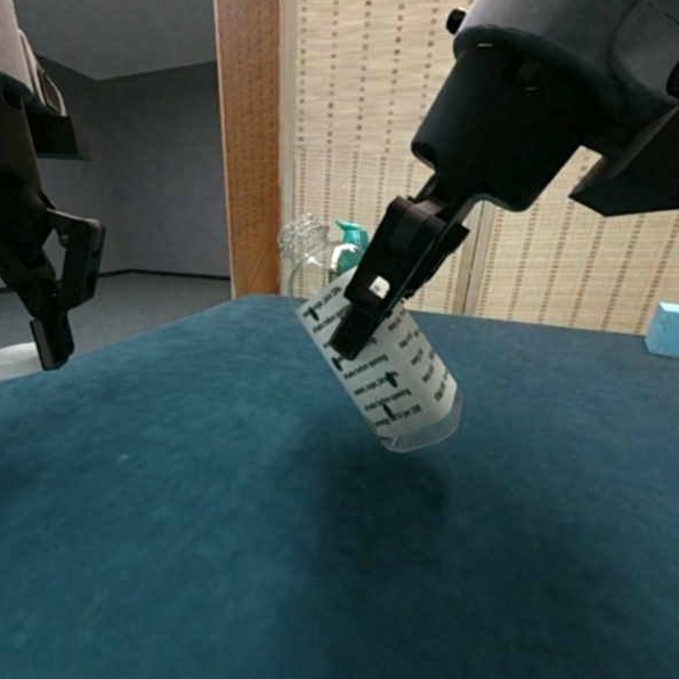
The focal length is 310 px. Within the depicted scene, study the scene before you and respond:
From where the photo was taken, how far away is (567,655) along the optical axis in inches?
6.03

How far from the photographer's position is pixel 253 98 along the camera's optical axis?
80.4 centimetres

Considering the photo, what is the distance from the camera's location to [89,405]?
0.30m

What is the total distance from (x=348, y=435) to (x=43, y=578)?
0.21 m

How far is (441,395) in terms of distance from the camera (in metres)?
0.20

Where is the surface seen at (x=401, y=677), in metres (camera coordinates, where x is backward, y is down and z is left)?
(-0.140, 0.143, -0.025)

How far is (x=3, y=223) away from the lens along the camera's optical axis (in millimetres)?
165

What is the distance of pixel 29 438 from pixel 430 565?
333 millimetres

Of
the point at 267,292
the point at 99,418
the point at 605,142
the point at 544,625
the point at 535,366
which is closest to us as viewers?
the point at 605,142

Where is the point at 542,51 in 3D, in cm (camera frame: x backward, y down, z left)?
(-12.1, -11.4, -7.9)

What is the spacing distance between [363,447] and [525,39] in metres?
0.27

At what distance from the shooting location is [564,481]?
0.25m

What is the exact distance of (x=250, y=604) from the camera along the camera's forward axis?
159 mm

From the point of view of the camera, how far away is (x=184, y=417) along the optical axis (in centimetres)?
29.5

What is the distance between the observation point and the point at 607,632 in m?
0.16

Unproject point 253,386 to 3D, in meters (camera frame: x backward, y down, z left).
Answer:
(-0.357, 0.053, 0.104)

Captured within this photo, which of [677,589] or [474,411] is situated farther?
[474,411]

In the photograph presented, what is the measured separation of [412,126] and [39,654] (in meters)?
0.89

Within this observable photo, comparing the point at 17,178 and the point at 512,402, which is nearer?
the point at 17,178

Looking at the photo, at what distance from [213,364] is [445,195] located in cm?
35.4

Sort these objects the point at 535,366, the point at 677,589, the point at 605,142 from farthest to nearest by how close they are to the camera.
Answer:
the point at 535,366, the point at 677,589, the point at 605,142

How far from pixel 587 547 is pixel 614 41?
0.832 feet

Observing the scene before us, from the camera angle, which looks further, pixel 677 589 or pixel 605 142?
pixel 677 589
